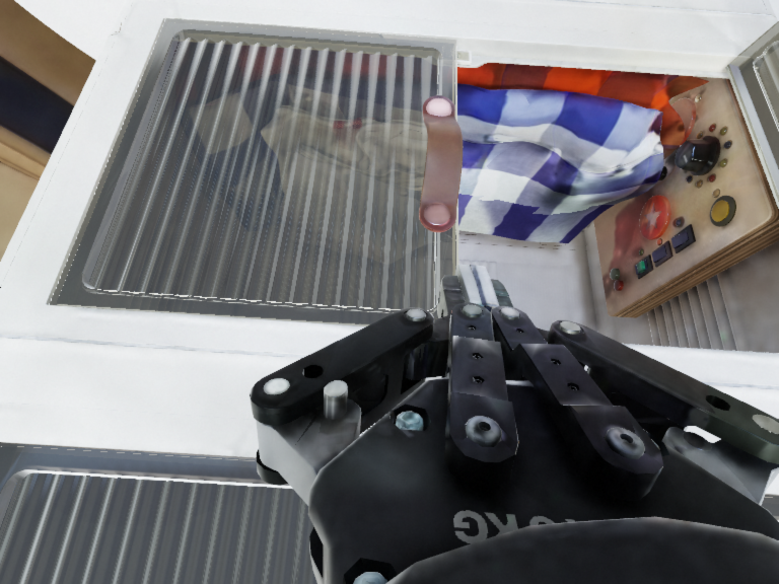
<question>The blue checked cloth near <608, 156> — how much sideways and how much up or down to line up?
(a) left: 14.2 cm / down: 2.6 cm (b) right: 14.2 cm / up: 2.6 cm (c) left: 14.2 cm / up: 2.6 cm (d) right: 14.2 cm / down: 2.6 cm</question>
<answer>(b) right: 14.2 cm / up: 2.6 cm</answer>
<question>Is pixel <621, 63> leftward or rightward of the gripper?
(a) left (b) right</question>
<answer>(b) right</answer>
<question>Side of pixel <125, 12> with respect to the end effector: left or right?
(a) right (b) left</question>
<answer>(b) left</answer>
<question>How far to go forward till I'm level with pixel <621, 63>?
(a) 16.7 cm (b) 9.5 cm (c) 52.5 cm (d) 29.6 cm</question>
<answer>(a) 16.7 cm</answer>
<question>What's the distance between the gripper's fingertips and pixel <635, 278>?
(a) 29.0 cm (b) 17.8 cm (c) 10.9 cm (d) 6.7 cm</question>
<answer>(a) 29.0 cm</answer>
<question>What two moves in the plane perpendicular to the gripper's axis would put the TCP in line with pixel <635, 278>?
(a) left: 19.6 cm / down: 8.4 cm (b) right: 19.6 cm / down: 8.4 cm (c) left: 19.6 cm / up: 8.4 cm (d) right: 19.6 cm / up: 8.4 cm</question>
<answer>(b) right: 19.6 cm / down: 8.4 cm</answer>
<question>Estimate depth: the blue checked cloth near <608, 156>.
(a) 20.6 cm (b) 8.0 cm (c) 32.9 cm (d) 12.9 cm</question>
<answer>(c) 32.9 cm</answer>
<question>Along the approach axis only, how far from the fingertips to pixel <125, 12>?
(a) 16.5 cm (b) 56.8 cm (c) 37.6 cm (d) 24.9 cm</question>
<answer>(a) 16.5 cm</answer>
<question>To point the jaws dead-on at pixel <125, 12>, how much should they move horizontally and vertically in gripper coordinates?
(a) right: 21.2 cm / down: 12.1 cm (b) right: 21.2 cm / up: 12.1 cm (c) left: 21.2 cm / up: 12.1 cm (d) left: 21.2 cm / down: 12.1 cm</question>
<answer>(c) left: 21.2 cm / up: 12.1 cm</answer>
